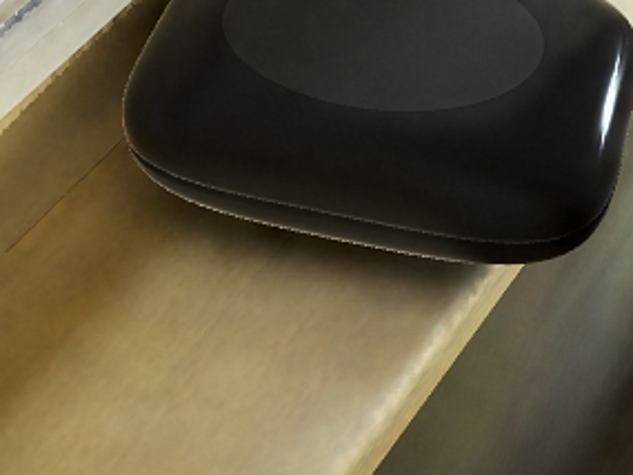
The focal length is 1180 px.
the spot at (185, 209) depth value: 22.5 centimeters.
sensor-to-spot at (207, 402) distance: 19.9 centimeters.
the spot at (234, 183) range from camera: 20.0 centimeters.
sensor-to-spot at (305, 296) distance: 21.1 centimeters.
